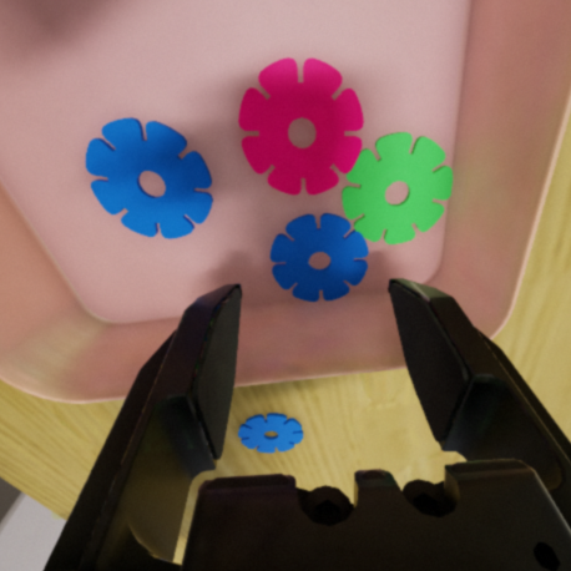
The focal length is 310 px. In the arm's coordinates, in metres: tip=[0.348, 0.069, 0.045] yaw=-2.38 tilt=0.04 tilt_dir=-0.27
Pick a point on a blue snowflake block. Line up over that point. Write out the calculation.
Blue snowflake block: at (130, 134)
Where the gripper would land: (315, 256)
Gap right in the picture ≈ -0.061 m
Gap up in the picture ≈ 0.046 m
Picture right, in the arm's axes = (cos(yaw), sin(yaw)) = (cos(-2.38), sin(-2.38)) = (-0.724, -0.690)
Picture up, in the arm's axes = (-sin(yaw), cos(yaw)) = (0.690, -0.724)
Move = gap right × picture right + gap up × picture up = -0.061 × (-0.724, -0.690) + 0.046 × (0.690, -0.724) = (0.076, 0.009) m
New position = tip + move = (0.348, 0.069) + (0.076, 0.009) = (0.424, 0.078) m
Length of the move = √(0.076² + 0.009²) = 0.077 m
Already lined up (within 0.02 m)? 0.077 ≥ 0.02, so no
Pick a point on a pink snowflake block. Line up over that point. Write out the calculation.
Pink snowflake block: at (316, 109)
Where the gripper would land: (315, 256)
Gap right in the picture ≈ -0.001 m
Gap up in the picture ≈ 0.054 m
Picture right, in the arm's axes = (cos(yaw), sin(yaw)) = (cos(-2.38), sin(-2.38)) = (-0.724, -0.690)
Picture up, in the arm's axes = (-sin(yaw), cos(yaw)) = (0.690, -0.724)
Move = gap right × picture right + gap up × picture up = -0.001 × (-0.724, -0.690) + 0.054 × (0.690, -0.724) = (0.038, -0.038) m
New position = tip + move = (0.348, 0.069) + (0.038, -0.038) = (0.386, 0.031) m
Length of the move = √(0.038² + (-0.038)²) = 0.054 m
Already lined up (within 0.02 m)? 0.054 ≥ 0.02, so no
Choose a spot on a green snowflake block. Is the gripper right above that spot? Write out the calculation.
Green snowflake block: at (375, 177)
Where the gripper would land: (315, 256)
Gap right in the picture ≈ 0.021 m
Gap up in the picture ≈ 0.034 m
Picture right, in the arm's axes = (cos(yaw), sin(yaw)) = (cos(-2.38), sin(-2.38)) = (-0.724, -0.690)
Picture up, in the arm's axes = (-sin(yaw), cos(yaw)) = (0.690, -0.724)
Move = gap right × picture right + gap up × picture up = 0.021 × (-0.724, -0.690) + 0.034 × (0.690, -0.724) = (0.008, -0.039) m
New position = tip + move = (0.348, 0.069) + (0.008, -0.039) = (0.356, 0.030) m
Length of the move = √(0.008² + (-0.039)²) = 0.040 m
Lined up (within 0.02 m)? 0.040 ≥ 0.02, so no
